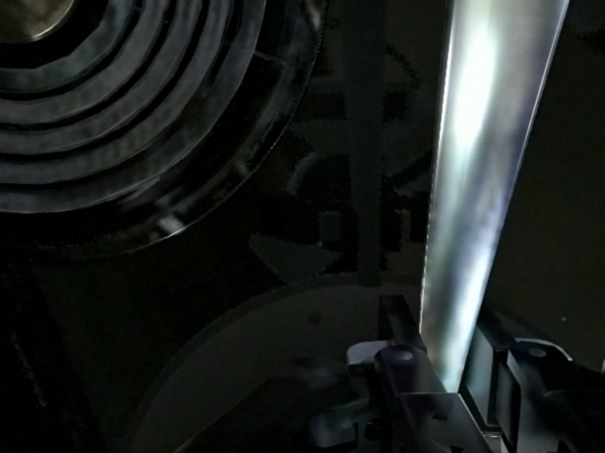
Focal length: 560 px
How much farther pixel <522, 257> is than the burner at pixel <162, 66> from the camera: 31 mm.
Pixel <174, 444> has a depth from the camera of 250 mm.
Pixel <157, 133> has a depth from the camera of 205 mm.
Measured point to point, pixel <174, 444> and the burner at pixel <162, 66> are 164 mm apart.
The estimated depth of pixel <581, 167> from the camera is 223 mm.
